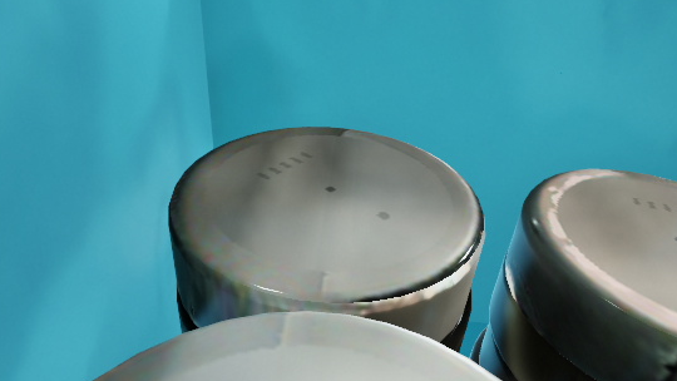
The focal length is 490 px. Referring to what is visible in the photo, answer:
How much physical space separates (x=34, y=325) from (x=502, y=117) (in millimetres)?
203

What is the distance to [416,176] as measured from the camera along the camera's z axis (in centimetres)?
19.3

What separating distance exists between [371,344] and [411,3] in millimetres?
153

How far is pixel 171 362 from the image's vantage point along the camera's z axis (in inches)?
4.00

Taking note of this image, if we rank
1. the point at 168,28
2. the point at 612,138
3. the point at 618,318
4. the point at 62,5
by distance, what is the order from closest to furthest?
the point at 62,5
the point at 618,318
the point at 168,28
the point at 612,138

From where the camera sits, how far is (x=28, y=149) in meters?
0.108

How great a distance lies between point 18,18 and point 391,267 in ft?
0.363

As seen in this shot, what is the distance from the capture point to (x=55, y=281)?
4.80 inches

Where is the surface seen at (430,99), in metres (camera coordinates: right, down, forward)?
(0.044, -0.043, 0.231)

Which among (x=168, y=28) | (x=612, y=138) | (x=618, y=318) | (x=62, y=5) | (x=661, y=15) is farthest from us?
(x=612, y=138)

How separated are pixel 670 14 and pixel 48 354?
0.835ft

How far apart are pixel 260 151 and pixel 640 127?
7.09 inches

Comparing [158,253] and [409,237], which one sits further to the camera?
[158,253]

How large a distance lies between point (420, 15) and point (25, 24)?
153 mm

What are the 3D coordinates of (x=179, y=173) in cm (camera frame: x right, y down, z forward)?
(-6.7, -0.7, 20.5)

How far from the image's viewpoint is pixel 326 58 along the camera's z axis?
0.733 ft

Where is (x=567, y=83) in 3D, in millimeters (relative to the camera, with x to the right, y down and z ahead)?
(105, -49, 222)

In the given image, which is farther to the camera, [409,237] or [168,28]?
[168,28]

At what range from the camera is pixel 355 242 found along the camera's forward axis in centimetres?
15.4

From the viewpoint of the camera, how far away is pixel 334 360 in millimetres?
105

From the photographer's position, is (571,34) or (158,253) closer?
(158,253)

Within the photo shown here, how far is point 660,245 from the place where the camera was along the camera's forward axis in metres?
0.182

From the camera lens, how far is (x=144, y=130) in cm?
16.7
